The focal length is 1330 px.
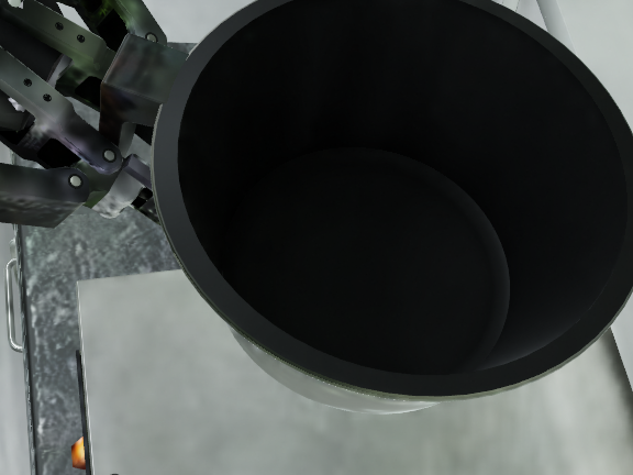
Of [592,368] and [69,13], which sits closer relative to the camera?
[592,368]

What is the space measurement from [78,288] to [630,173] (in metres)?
0.293

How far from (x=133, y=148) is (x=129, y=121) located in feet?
2.587

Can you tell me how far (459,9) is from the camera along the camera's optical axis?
1.696 ft

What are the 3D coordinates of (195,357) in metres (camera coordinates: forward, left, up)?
(0.640, 0.058, -0.058)

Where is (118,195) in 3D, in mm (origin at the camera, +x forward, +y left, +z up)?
(499, 74, 16)

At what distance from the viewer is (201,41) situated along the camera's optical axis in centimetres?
48.9

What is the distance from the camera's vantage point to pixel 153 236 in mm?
1212

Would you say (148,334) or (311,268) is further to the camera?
(148,334)

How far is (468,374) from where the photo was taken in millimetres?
432

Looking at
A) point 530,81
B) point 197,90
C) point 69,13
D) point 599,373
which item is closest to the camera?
point 197,90

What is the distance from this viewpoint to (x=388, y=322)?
1.737 feet

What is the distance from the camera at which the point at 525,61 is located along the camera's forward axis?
51.7 centimetres

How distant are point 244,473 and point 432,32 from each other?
220 millimetres

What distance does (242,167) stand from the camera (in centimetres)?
53.4

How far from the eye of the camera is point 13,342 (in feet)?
4.219

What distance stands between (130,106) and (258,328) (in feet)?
0.335
